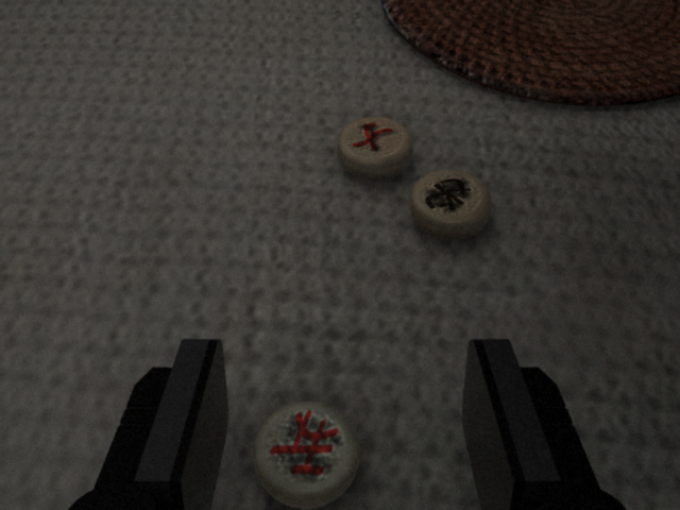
If you measured straight from the point at (105, 489) to the point at (462, 186) with a ruler, what would you get?
Measured in 3D, the distance from the point at (105, 489) to the point at (462, 186) is 0.167 meters.
So how far away from us is the point at (514, 73) in this picture?
The z-distance from the camera to the point at (514, 73) is 0.290 meters.
Given the point at (462, 186) and the point at (621, 54), return the one farther from the camera.
Out of the point at (462, 186) and the point at (621, 54), the one further from the camera is the point at (621, 54).
the camera and the point at (524, 39) less than 0.5 meters apart?
yes
Estimate depth: the point at (105, 489).
The range from the camera to the point at (105, 489) is 0.103 meters.
Looking at this photo, is the point at (488, 87) or the point at (176, 397) farther from where the picture was taken?
Comparing how far the point at (488, 87) and the point at (176, 397) are from the camera, the farther is the point at (488, 87).
